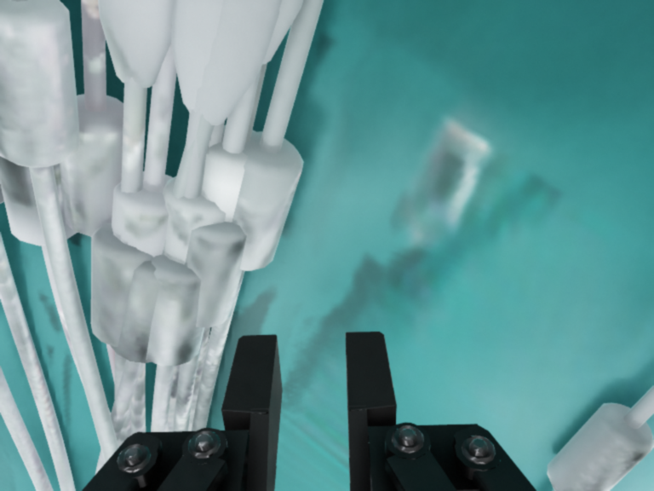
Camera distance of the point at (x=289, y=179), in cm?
13.5 cm.
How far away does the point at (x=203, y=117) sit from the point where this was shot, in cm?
12.5 cm.
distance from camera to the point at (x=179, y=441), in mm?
97 mm.
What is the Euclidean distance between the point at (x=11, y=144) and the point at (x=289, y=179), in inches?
2.2 in.
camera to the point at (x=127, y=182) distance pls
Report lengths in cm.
13.6 cm.
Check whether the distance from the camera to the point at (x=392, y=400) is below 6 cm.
No.
